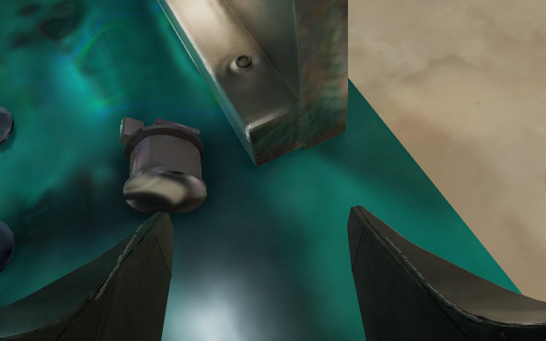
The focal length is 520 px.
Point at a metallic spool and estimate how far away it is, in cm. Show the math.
Pixel: (151, 159)
Endpoints: (130, 166), (200, 162)
Size in pixels = sqrt((200 - 130)^2 + (166 - 162)^2) = 70 px
Actual size ≈ 2.8 cm
Depth = focal length * actual size / size in pixels = 520 * 2.8 / 70 = 20.8 cm
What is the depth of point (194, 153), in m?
0.214
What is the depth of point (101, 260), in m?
0.107
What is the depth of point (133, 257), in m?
0.112
